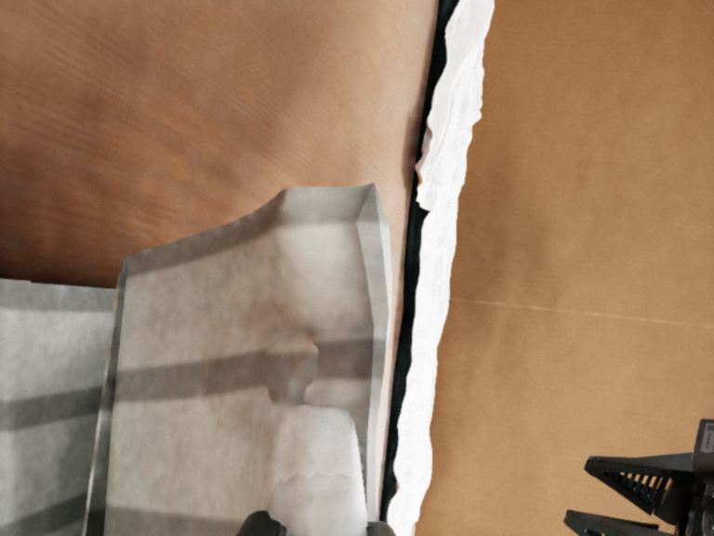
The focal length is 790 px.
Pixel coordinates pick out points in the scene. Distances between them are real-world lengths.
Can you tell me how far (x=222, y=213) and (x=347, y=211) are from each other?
186 mm

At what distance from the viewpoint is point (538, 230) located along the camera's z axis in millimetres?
1003

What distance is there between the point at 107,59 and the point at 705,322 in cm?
90.1

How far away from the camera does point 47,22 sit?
7.06 inches

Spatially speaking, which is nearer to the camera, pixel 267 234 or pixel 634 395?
pixel 267 234

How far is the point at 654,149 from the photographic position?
3.225 feet

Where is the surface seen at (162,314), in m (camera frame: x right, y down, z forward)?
(-0.038, 0.009, 0.152)

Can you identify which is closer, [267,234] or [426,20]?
[267,234]

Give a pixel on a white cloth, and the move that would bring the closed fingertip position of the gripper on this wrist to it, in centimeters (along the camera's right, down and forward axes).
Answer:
[456,111], offset (9.7, -18.0, 62.2)

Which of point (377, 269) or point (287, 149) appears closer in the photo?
point (377, 269)

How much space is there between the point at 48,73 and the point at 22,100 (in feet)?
0.038

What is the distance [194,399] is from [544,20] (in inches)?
39.00

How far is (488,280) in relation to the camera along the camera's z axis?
101.1 centimetres

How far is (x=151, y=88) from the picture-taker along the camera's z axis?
229 millimetres

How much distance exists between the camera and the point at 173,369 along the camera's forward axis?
0.146m

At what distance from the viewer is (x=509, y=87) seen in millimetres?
1028

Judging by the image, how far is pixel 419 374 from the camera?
709 mm

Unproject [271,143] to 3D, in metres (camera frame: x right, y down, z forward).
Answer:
(-0.037, -0.053, 0.334)
